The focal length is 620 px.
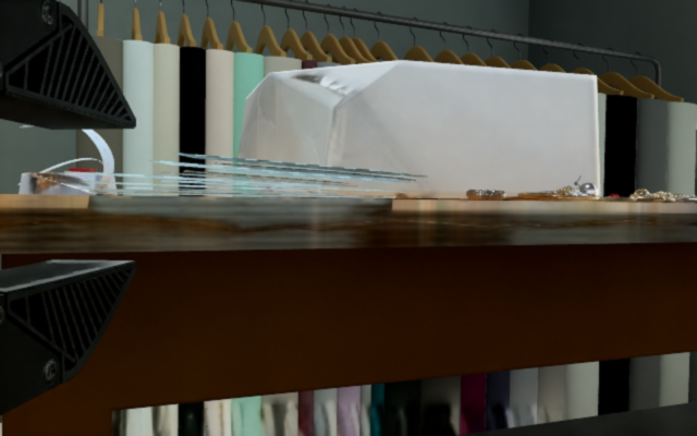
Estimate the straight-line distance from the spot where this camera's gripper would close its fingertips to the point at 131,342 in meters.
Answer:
0.150

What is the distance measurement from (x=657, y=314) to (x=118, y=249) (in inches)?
14.72

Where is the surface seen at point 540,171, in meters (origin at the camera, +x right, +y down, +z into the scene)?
(0.188, -0.045, 0.610)

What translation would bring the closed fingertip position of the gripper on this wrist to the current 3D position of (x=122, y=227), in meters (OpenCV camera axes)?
(-0.012, 0.011, 0.055)

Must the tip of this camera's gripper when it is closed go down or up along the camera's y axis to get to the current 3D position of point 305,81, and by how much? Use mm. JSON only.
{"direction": "up", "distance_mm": 127}

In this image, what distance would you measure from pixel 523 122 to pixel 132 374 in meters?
0.435

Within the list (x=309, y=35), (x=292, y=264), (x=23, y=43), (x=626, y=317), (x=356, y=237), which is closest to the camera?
(x=23, y=43)

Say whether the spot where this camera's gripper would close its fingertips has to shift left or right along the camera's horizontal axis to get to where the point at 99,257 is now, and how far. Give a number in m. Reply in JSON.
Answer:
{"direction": "left", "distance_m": 0.047}

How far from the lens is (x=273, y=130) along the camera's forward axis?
2.141 ft

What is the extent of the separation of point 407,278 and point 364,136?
0.683 ft

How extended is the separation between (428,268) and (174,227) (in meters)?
0.175

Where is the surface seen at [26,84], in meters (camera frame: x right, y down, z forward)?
(-0.068, -0.028, 0.133)

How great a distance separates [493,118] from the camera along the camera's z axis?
0.593m

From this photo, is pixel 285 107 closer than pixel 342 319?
No

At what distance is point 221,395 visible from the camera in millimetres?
336

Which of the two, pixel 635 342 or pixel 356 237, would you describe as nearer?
pixel 356 237

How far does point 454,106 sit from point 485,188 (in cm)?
8.2

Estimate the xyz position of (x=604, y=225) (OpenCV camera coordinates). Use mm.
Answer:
(136, 4, 330)

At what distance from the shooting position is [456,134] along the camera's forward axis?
1.902ft

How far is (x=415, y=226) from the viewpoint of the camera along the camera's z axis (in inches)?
11.45

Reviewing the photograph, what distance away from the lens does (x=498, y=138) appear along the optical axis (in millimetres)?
594

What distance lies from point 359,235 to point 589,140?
433 mm

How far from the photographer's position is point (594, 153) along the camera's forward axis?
63.3 centimetres

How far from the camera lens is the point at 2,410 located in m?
0.125

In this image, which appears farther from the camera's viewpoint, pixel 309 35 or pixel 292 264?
pixel 309 35

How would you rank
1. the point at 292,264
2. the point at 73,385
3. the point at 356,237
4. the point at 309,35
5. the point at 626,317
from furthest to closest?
the point at 309,35 → the point at 626,317 → the point at 292,264 → the point at 73,385 → the point at 356,237

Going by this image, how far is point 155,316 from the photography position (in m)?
0.322
